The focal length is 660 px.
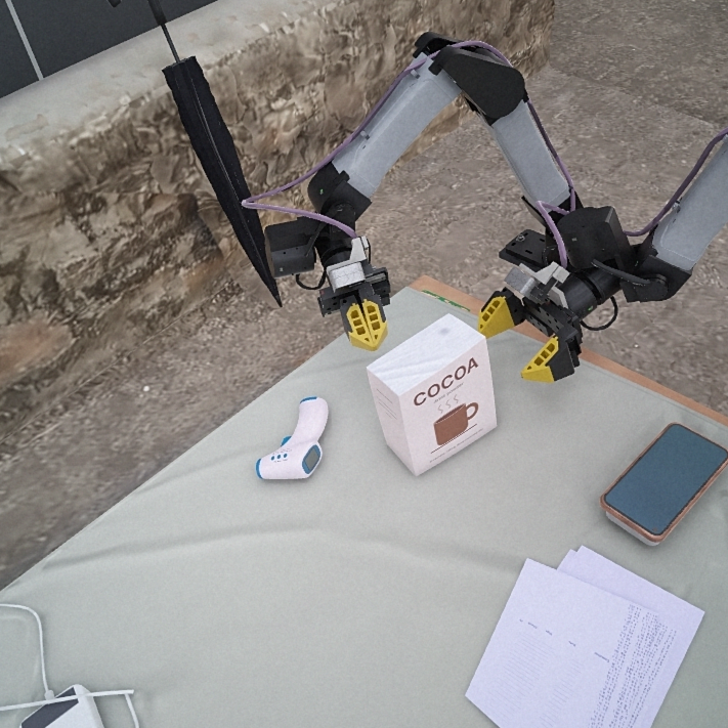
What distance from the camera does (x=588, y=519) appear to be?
797mm

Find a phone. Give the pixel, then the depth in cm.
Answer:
[667,488], 76.8 cm

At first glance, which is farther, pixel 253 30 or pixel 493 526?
pixel 253 30

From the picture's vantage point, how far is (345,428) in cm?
96.1

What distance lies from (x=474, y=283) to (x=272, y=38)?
825mm

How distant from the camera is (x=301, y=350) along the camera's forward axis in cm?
173.3

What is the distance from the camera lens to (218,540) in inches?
33.96

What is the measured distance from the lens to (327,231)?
2.957ft

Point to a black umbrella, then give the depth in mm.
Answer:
[184, 89], 1466 mm

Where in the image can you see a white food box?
[438, 389]

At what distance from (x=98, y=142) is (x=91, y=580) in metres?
0.995

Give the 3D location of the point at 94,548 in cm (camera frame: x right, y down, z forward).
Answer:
(-36.4, 24.9, 88.8)

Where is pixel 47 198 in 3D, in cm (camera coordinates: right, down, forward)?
(-67.2, -35.2, 139.9)

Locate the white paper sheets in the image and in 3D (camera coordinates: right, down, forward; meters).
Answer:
[566,650], at (0.214, 0.303, 0.694)

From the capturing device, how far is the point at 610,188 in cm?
208.9

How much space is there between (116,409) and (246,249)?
20.61 inches

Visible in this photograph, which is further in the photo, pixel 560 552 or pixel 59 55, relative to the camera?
pixel 59 55

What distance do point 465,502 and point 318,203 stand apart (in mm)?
436

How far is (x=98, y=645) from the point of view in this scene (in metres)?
0.786

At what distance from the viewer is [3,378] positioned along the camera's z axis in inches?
60.72

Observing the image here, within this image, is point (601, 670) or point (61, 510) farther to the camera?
point (61, 510)
